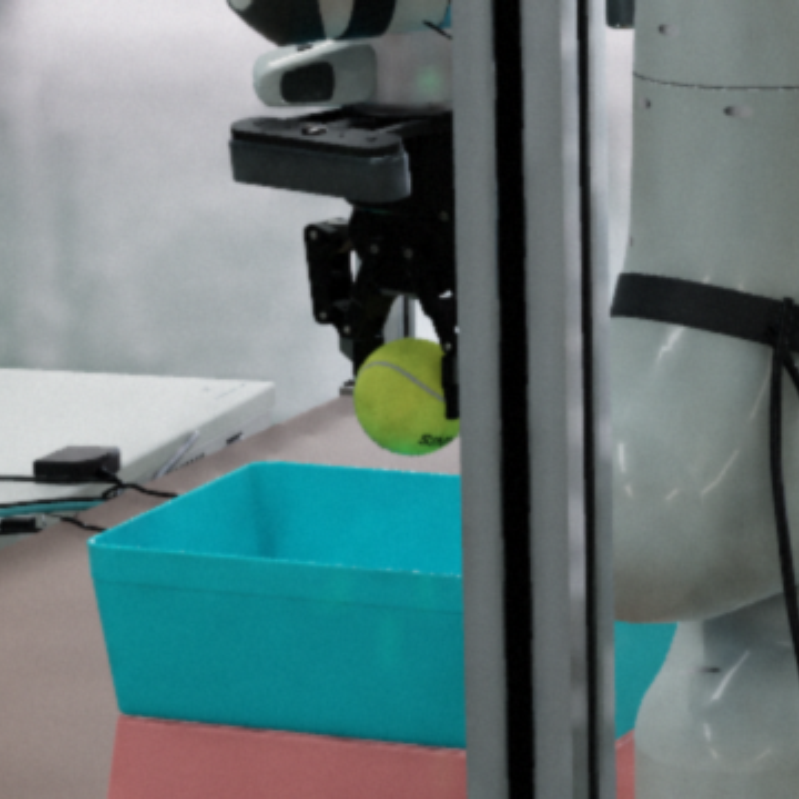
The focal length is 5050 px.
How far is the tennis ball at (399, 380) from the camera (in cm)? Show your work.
Real size ≈ 6.6 cm
Endpoints: (392, 341), (414, 454)
Apparent size = √((414 - 392)² + (454 - 341)²) = 115 px
Depth = focal length × real size / apparent size = 5050 × 6.6 / 115 = 289.8 cm
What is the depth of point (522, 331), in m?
1.662
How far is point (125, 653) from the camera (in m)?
2.921
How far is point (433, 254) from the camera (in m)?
2.859
